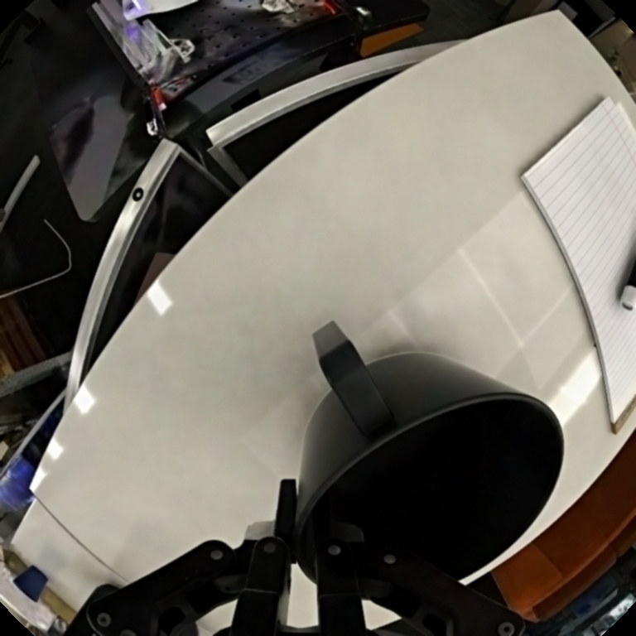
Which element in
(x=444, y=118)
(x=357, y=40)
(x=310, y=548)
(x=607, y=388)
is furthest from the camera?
(x=357, y=40)

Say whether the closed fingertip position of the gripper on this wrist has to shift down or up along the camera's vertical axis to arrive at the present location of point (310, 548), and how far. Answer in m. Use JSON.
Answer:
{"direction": "down", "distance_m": 0.021}

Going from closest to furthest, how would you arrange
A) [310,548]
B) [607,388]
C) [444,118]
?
[310,548]
[444,118]
[607,388]

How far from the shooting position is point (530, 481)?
0.111 meters

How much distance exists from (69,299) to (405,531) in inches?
70.83

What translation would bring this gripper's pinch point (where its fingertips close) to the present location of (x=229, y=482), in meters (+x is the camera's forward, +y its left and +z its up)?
(0.065, 0.060, -0.038)

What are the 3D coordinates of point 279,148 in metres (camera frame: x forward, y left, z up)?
(0.321, 0.048, 0.210)

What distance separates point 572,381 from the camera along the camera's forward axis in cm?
18.1

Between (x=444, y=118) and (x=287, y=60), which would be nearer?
(x=444, y=118)

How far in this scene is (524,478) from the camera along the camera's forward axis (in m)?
0.116

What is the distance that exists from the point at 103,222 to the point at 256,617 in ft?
5.389

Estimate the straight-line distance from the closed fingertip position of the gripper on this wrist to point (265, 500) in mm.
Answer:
93

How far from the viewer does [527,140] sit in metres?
0.151

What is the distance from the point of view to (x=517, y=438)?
0.415ft

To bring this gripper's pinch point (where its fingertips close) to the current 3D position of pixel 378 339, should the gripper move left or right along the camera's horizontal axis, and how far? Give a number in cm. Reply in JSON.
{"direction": "right", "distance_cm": 4.2}

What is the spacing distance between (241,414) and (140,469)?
0.378 feet

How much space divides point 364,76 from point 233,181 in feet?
3.578

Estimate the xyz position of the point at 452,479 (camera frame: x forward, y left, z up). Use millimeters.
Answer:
(168, -94, -112)

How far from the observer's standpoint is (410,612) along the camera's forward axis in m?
0.063

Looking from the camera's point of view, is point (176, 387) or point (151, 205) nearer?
point (176, 387)

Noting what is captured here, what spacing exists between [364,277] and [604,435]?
323mm

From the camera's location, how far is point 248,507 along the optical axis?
193 millimetres

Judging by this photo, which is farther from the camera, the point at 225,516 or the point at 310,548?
the point at 225,516

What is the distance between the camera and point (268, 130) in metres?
0.266

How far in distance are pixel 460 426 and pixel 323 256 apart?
0.473ft

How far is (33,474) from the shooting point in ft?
0.900

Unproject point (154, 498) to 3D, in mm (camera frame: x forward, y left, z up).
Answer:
(194, 142, -157)
